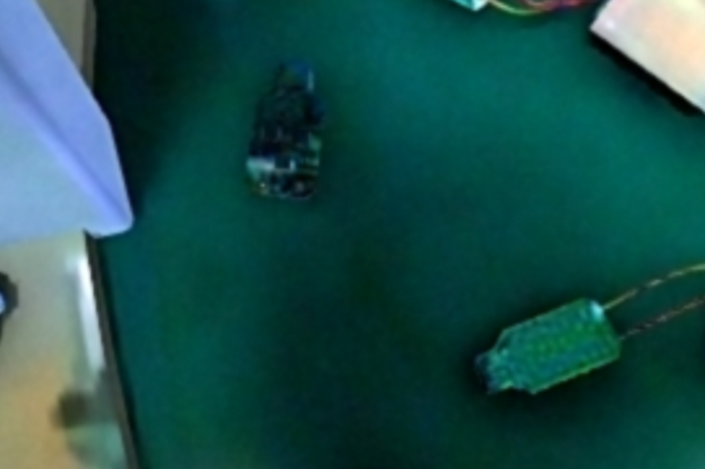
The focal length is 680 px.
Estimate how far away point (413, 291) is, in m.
0.204
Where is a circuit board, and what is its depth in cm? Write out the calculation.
Location: (301, 120)
Edge pixels: (278, 196), (295, 62)
Size in pixels = √((295 − 278)² + (196 − 62)²) = 135 px
Actual size ≈ 4.1 cm
Depth = focal length × actual size / size in pixels = 680 × 4.1 / 135 = 20.7 cm
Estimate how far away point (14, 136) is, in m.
0.127
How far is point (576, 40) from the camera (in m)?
0.225
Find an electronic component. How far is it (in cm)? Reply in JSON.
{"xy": [682, 50], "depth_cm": 20.9}
